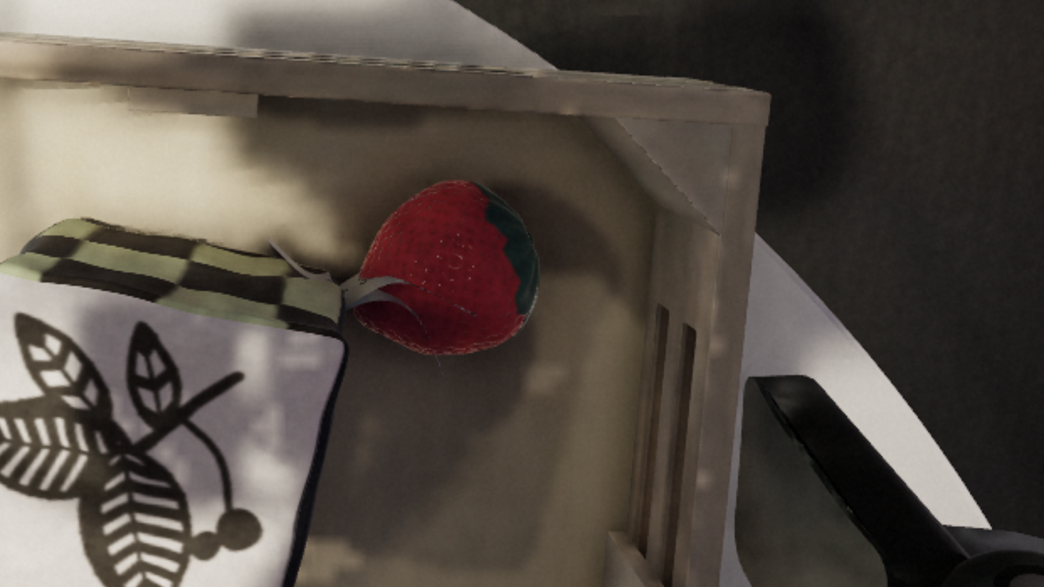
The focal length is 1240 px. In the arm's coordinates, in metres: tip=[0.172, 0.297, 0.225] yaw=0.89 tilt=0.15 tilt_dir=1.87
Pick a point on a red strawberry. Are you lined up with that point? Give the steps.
Red strawberry: pixel (449, 254)
Going straight down, the gripper lands at: (287, 167)
Offset right in the picture ≈ 0.038 m
Offset up in the picture ≈ -0.017 m
Picture right, in the arm's axes = (cos(yaw), sin(yaw)) = (cos(0.89), sin(0.89)) = (0.629, 0.777)
Picture up, in the arm's axes = (-sin(yaw), cos(yaw)) = (-0.777, 0.629)
Move = offset right × picture right + offset up × picture up = 0.038 × (0.629, 0.777) + (-0.017) × (-0.777, 0.629) = (0.037, 0.019) m
Goal = tip + move = (0.172, 0.297) + (0.037, 0.019) = (0.209, 0.316) m
Distance to move = √(0.037² + 0.019²) = 0.042 m
Lined up (within 0.02 m)? 0.042 ≥ 0.02, so no
